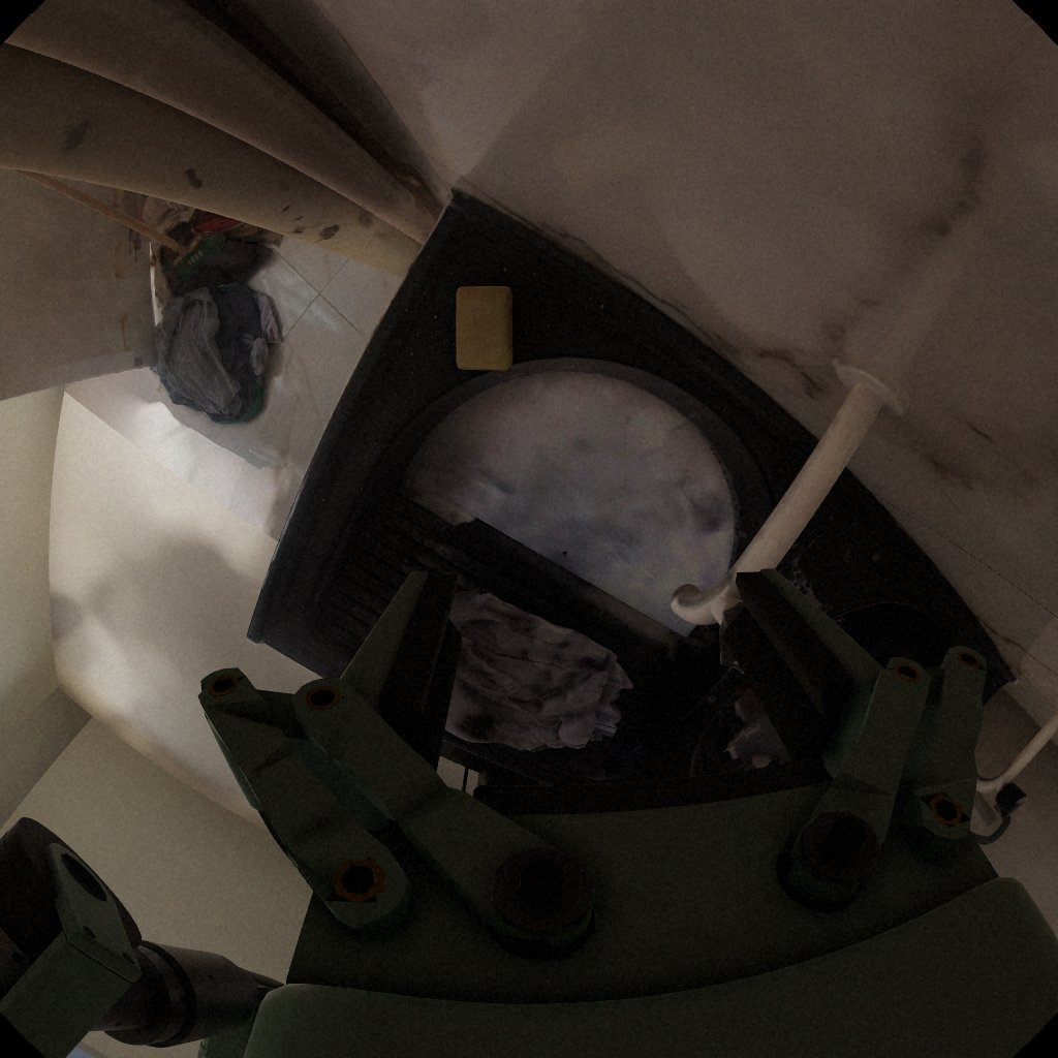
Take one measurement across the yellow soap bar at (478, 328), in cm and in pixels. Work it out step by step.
Actual span ≈ 4.7 cm
Opposite edges: (455, 328), (512, 328)
Span in the image = 512 - 455 = 57 px
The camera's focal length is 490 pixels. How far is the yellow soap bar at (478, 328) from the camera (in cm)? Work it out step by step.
Distance = focal length * actual span / span in the image = 490 * 4.7 / 57 = 40.4 cm
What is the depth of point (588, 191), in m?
0.199
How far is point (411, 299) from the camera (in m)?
0.387
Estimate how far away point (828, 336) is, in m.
0.178
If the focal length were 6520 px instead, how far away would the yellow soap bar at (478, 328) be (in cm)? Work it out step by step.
Distance = focal length * actual span / span in the image = 6520 * 4.7 / 57 = 537.6 cm
